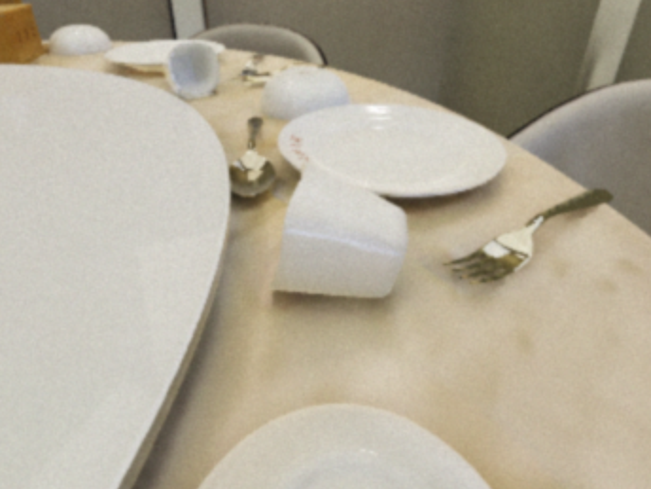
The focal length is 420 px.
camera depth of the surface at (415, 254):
28.1 centimetres
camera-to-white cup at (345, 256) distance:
21.8 centimetres
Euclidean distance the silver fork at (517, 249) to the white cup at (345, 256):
13.0 centimetres
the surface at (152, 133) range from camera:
37.0 centimetres
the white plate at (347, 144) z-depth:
40.4 centimetres
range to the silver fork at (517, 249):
28.0 centimetres
